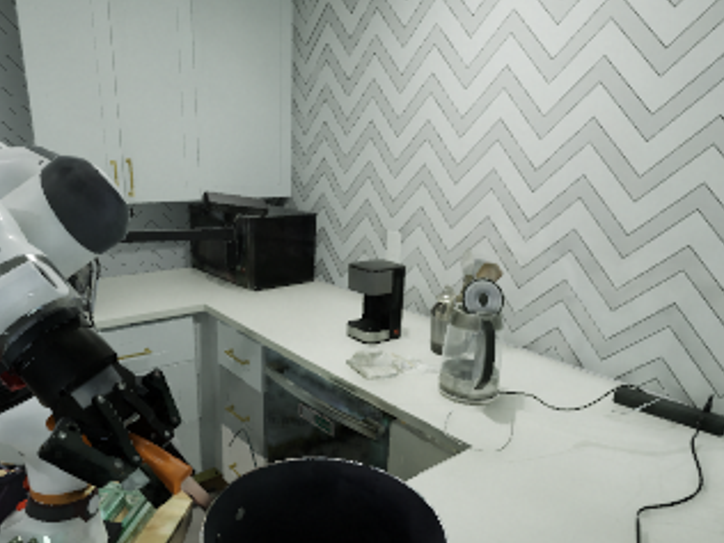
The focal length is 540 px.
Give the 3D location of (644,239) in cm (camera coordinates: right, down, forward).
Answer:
(73.7, -6.4, 151.6)

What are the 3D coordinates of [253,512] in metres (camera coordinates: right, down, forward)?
(-0.102, 0.224, 0.467)

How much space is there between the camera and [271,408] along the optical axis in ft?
6.198

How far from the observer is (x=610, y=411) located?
4.605 feet

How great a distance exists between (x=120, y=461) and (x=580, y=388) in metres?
1.395

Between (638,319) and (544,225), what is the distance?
38.5 cm

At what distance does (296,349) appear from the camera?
5.603 feet

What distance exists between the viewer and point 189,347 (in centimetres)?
215.6

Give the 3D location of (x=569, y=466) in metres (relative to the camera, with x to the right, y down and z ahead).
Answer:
(0.428, 0.423, 1.135)

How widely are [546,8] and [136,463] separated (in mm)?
1682

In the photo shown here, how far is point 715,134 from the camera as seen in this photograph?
1385 mm

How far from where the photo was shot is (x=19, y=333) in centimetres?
41.0

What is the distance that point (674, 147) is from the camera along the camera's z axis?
1451 millimetres

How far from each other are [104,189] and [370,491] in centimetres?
38.8

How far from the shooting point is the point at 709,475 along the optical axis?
1136mm

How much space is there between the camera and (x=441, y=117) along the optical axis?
198.3 centimetres
